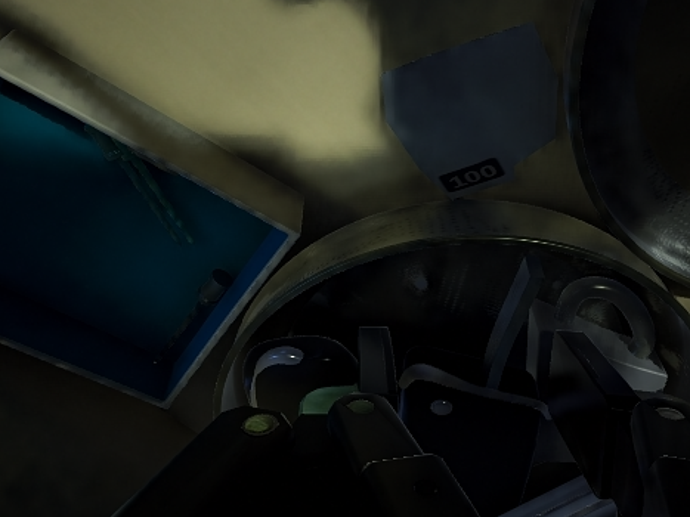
How far is pixel (469, 312) away from pixel (469, 102)? I need it in cm. 6.0 centimetres
Length of the straight line joining the flat card at pixel (492, 115) and pixel (436, 207)? I need it in cm. 2.3 centimetres
Straight-line distance, the small metal pin at pixel (212, 293) to pixel (371, 516)? I need it in cm. 9.1 centimetres
Find which of pixel (469, 102) and pixel (469, 312) lies farther from the camera. pixel (469, 312)
From this vantage point, how far off is the flat card at pixel (492, 115)? I need it in cm. 14.6 centimetres
